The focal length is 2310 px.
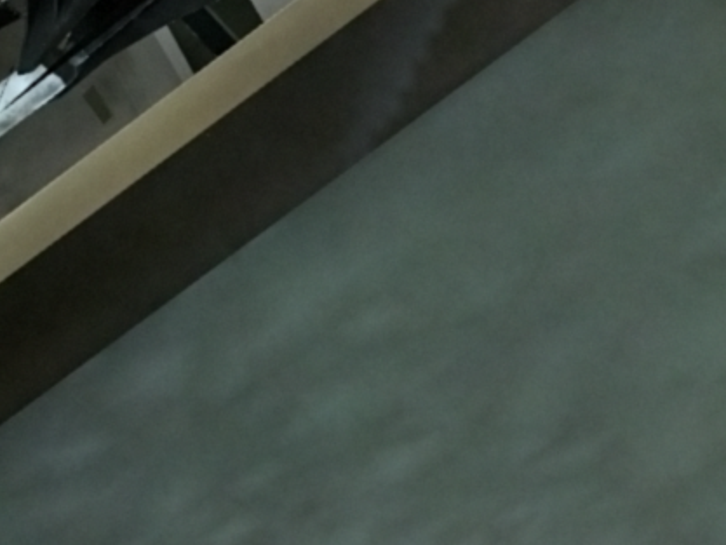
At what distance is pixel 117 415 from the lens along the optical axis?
89.5 centimetres

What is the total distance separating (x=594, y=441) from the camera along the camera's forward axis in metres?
1.072

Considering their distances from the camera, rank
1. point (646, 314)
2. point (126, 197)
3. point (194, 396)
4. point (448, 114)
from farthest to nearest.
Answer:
1. point (646, 314)
2. point (194, 396)
3. point (448, 114)
4. point (126, 197)

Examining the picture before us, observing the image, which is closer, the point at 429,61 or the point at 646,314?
the point at 429,61

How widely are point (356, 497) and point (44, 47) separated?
0.458 metres

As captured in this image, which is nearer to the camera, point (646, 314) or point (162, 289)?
point (162, 289)

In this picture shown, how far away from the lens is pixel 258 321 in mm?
888

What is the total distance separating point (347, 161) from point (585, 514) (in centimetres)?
35.7

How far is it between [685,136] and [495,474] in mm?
211

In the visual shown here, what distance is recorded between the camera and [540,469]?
1.069 metres

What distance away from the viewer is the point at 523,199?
0.903 meters

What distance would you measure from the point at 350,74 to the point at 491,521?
35.8 centimetres

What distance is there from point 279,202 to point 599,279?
0.647 feet

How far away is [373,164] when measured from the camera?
33.32 inches

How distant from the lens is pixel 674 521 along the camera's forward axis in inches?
46.03

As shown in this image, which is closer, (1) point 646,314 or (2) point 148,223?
(2) point 148,223

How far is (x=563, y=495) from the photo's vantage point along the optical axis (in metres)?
1.098

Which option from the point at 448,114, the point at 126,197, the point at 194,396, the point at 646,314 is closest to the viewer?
the point at 126,197

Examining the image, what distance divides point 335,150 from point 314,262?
7.2cm

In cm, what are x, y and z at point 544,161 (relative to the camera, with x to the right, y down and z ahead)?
(7.0, -4.3, 89.0)

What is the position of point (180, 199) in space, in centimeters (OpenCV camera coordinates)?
(-6.3, -2.5, 79.9)

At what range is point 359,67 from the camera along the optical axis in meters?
0.787

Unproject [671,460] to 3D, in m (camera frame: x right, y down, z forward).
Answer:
(0.149, 0.091, 1.119)
